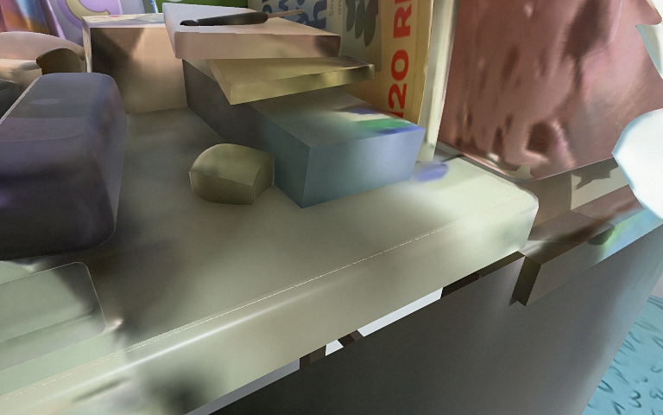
Prompt: Which is the far one, the pale pink notepad located at 305,43 or the spot at 325,20? Reply in plain English.
Response: Between the pale pink notepad located at 305,43 and the spot at 325,20, the object deeper in the scene is the spot at 325,20.

Prompt: Nearer to camera: the olive-grey rounded block located at 212,171, or the spot at 382,97? Reply in plain English.
Response: Of the olive-grey rounded block located at 212,171 and the spot at 382,97, the camera is closer to the olive-grey rounded block located at 212,171.

Prompt: How much further from the lens than the spot at 524,12 is the spot at 403,100? A rough figure will do. Reply in plain English.
Response: Relative to the spot at 524,12, the spot at 403,100 is further back by 4 cm.

Prompt: So is the spot at 177,56 further from the camera than 10 cm, would you say?
Response: Yes

